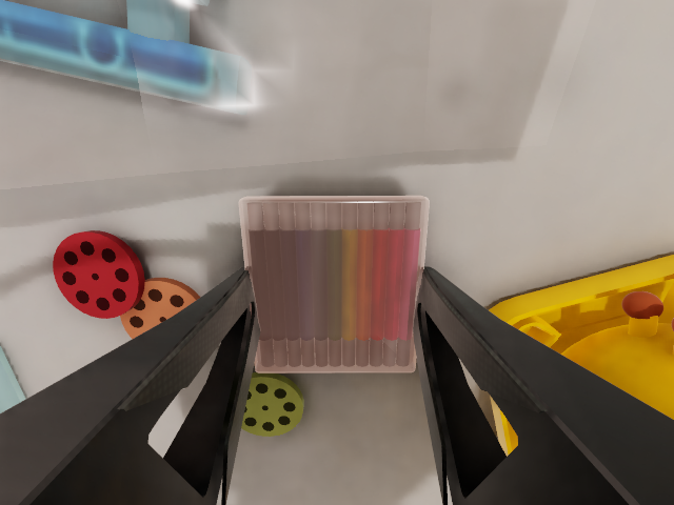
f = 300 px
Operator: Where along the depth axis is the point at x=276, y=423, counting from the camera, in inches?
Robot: 4.8
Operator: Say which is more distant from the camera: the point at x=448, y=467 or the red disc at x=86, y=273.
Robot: red disc at x=86, y=273
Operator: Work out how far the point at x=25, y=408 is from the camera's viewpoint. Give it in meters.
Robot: 0.042
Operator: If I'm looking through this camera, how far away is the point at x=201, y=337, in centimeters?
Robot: 6.3
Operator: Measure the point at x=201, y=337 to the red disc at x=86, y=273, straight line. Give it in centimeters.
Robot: 6.7
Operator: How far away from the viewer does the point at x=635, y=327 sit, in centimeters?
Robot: 8.2
